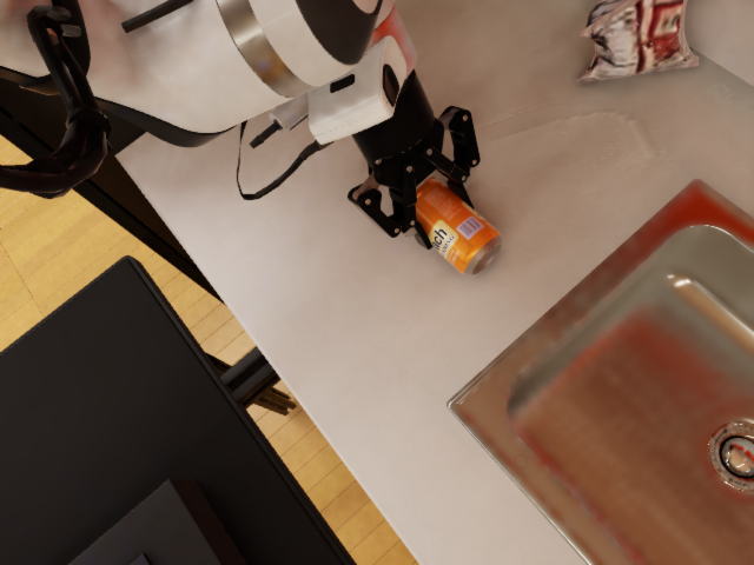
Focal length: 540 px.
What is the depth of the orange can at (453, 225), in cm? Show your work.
Real size ≈ 5.5 cm
Edge pixels: (434, 248), (469, 207)
Apparent size = √((469 − 434)² + (248 − 207)²) = 54 px
Depth = focal length × real size / apparent size = 540 × 5.5 / 54 = 55.0 cm
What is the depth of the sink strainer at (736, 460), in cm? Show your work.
Real size ≈ 4.4 cm
Edge pixels: (736, 435), (736, 476)
Apparent size = 476 − 435 = 41 px
Depth = focal length × real size / apparent size = 540 × 4.4 / 41 = 58.0 cm
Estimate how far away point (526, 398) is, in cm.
61.4
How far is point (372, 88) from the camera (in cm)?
38.3
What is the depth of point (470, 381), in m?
0.53
